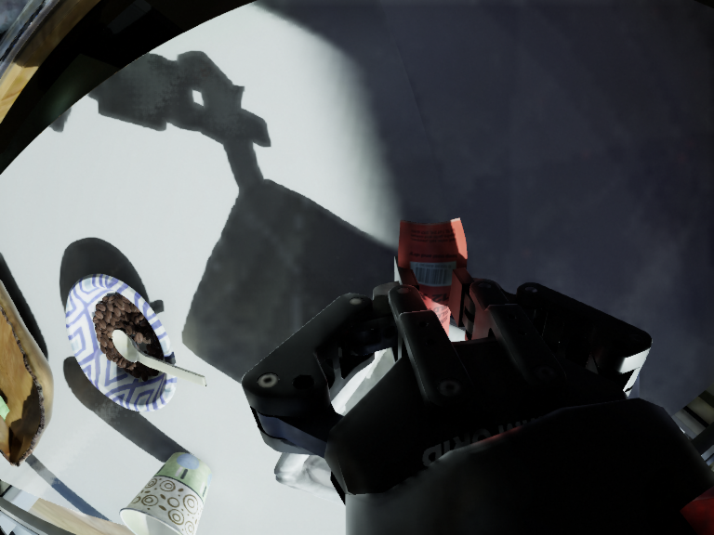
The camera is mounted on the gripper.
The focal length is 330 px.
- The white spoon at (x=129, y=345) and the white patterned paper cup at (x=175, y=510): distance?
- 18.3 centimeters
- Between point (x=274, y=294) and the patterned paper bowl at (x=156, y=390), what's the distance?
- 16.6 centimeters
- How far from the camera would you say the white patterned paper cup at (x=175, y=510) is?
- 23.7 centimeters
- distance camera point (x=544, y=198)
- 25.4 centimeters
- Can you measure point (x=62, y=176) to point (x=378, y=48)?
- 35.1 centimeters
- Find the real distance, not the image one, between point (x=544, y=198) and point (x=707, y=163).
- 30.4 centimeters
- Let me know the depth of the white spoon at (x=129, y=345).
- 28.5 centimeters
- How far into the scene is point (x=62, y=176), counting from the camera?
- 24.8 centimeters
